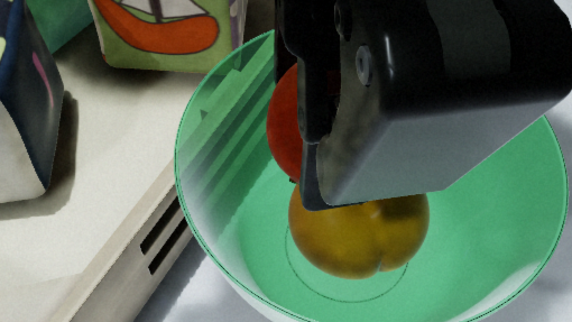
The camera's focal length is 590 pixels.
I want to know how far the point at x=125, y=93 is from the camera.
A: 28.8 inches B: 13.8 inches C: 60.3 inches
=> B
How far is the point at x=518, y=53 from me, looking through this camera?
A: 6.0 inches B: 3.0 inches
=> B
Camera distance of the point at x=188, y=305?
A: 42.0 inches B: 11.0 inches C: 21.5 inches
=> B
